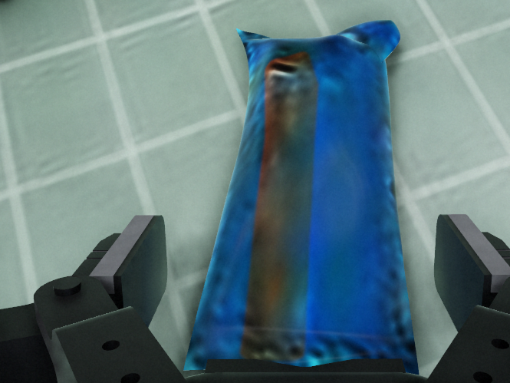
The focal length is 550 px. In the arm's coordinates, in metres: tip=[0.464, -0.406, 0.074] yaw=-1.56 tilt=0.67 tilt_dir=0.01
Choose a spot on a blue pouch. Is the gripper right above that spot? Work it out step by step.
Blue pouch: at (321, 195)
Going straight down, the gripper lands at: (300, 257)
Error right in the image ≈ 0.006 m
Error up in the image ≈ 0.013 m
Image right, in the arm's axes = (cos(yaw), sin(yaw)) = (cos(-1.56), sin(-1.56)) = (0.011, -1.000)
Image up, in the arm's axes = (-sin(yaw), cos(yaw)) = (1.000, 0.011)
Move = error right × image right + error up × image up = 0.006 × (0.011, -1.000) + 0.013 × (1.000, 0.011) = (0.013, -0.006) m
New position = tip + move = (0.464, -0.406) + (0.013, -0.006) = (0.477, -0.412) m
Distance to move = √(0.013² + (-0.006)²) = 0.014 m
Lined up (within 0.02 m)? 0.014 < 0.02, so yes
